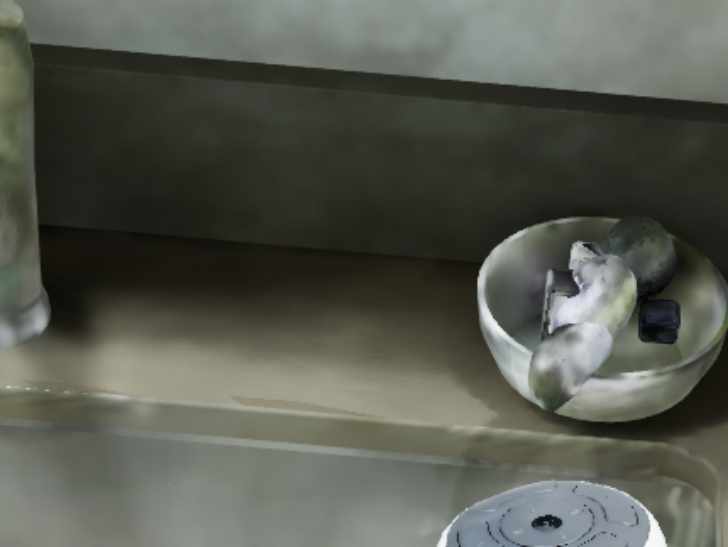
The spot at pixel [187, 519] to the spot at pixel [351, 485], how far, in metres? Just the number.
0.1

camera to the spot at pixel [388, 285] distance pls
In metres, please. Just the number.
1.3

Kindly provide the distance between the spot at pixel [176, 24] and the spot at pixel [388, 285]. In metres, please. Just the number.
0.2

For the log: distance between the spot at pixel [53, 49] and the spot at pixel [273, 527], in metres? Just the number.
0.3

